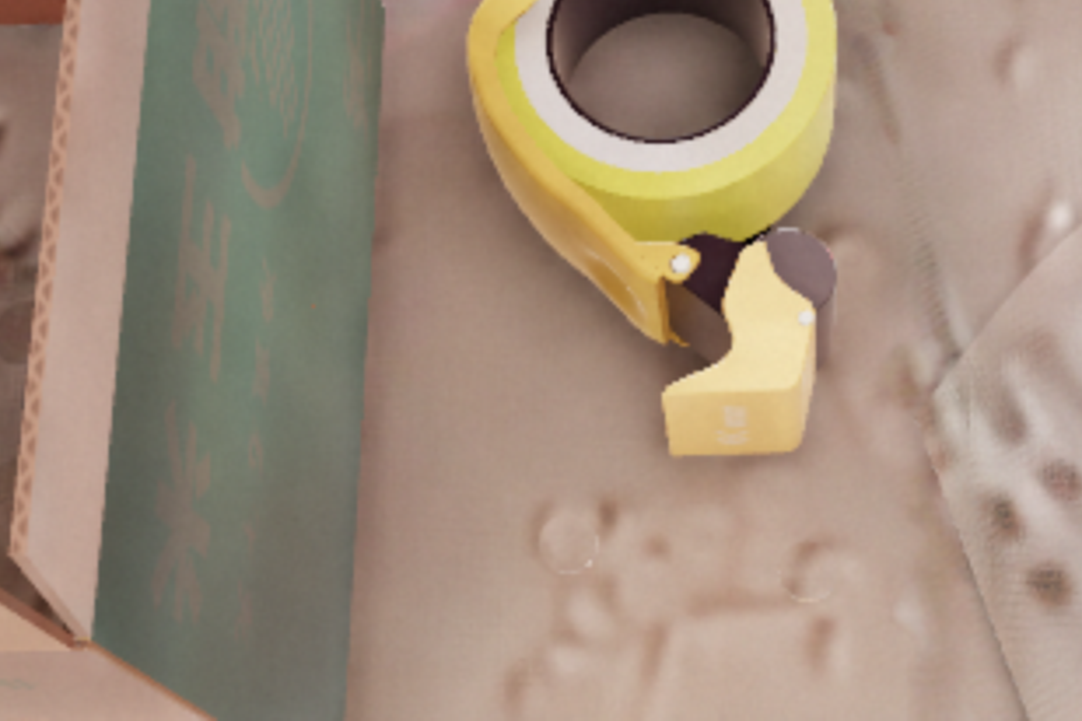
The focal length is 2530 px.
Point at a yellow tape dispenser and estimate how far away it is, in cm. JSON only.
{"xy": [712, 288], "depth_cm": 73.6}
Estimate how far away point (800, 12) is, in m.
0.773
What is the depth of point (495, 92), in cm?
76.1
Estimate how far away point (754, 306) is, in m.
0.730
